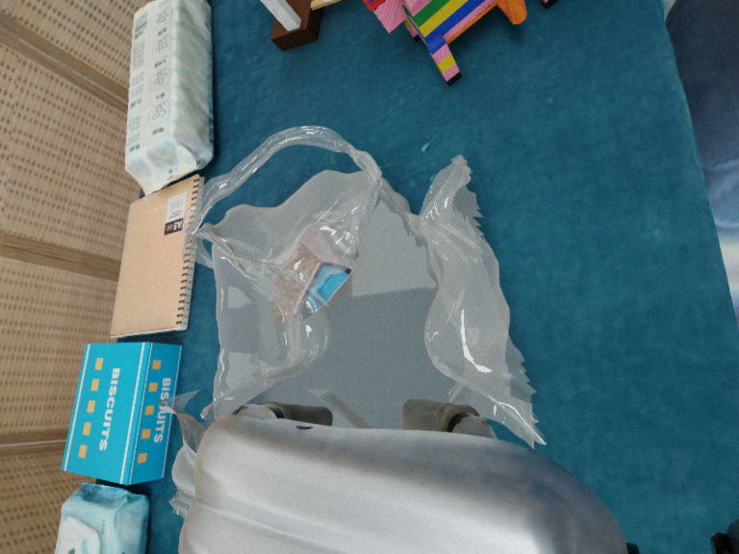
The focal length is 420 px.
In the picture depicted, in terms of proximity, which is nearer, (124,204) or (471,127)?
(471,127)

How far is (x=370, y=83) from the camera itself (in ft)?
1.631

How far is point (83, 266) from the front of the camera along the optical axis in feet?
4.046

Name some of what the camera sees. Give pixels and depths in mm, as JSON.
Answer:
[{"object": "plastic bag", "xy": [399, 315], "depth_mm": 409}, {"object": "long white tissue pack", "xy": [161, 48], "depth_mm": 622}, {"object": "blue cookie box", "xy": [128, 447], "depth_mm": 486}]

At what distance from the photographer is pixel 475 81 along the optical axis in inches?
16.84

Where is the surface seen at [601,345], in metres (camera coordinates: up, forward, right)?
(-0.053, 0.320, 0.178)

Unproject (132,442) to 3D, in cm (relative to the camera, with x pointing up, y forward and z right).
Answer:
(-19.0, 48.5, -27.0)

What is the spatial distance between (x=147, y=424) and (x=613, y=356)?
49.6 centimetres

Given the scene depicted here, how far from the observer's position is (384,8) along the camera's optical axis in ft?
1.229

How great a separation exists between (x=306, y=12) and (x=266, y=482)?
599 millimetres

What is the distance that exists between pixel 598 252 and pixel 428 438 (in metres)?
0.299

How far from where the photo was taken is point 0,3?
994mm

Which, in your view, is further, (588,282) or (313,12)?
(313,12)

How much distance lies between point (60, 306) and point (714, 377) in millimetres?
1416

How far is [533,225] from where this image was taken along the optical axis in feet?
1.200

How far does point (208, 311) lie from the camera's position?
21.42 inches

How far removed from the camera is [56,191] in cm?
115.8

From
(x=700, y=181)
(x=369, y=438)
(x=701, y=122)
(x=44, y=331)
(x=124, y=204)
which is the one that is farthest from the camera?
(x=124, y=204)
